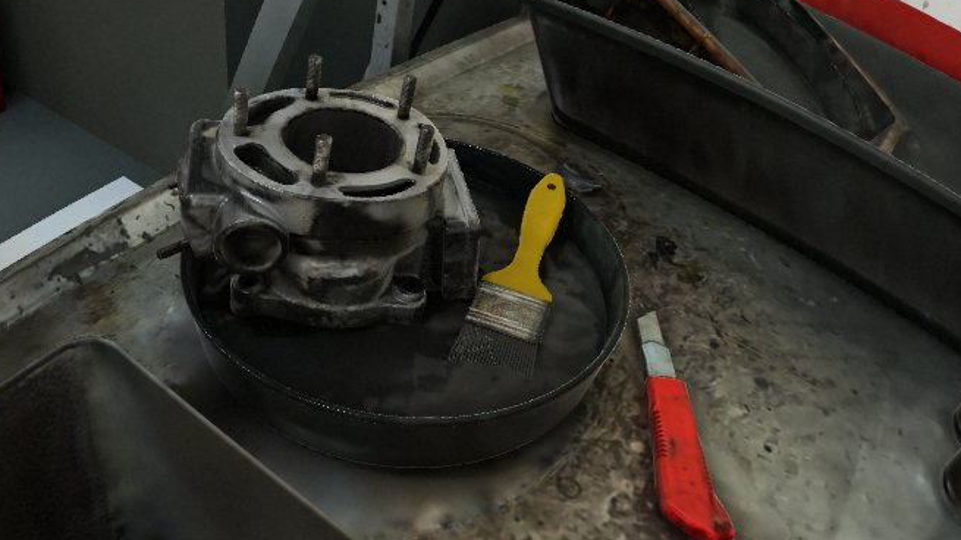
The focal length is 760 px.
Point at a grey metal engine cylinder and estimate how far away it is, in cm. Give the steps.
Pixel: (364, 244)
Endpoints: (176, 172), (476, 211)
Apparent size = √((476 - 176)² + (211 - 172)²) = 303 px
Actual size ≈ 17.1 cm
Distance = focal length · actual size / apparent size = 760 · 17.1 / 303 = 42.9 cm
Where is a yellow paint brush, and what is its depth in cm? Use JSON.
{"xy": [515, 291], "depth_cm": 45.5}
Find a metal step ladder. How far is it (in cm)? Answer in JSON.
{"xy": [278, 25], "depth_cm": 84.2}
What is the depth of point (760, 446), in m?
0.425
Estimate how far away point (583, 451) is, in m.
0.417
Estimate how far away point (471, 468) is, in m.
0.405
